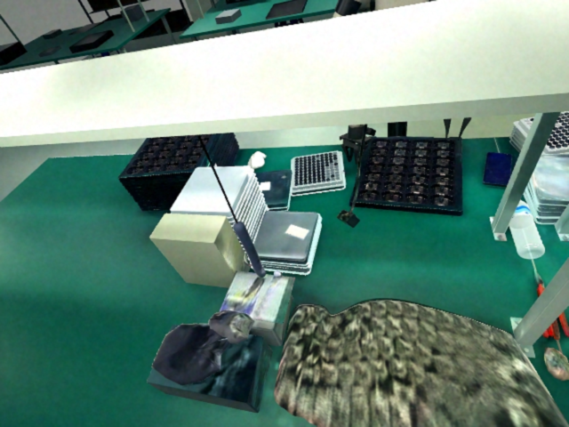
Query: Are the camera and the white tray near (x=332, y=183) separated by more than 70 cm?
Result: Yes
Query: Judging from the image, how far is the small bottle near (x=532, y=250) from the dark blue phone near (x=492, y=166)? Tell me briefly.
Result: 39.1 cm or so.
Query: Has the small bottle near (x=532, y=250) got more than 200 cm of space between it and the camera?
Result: No
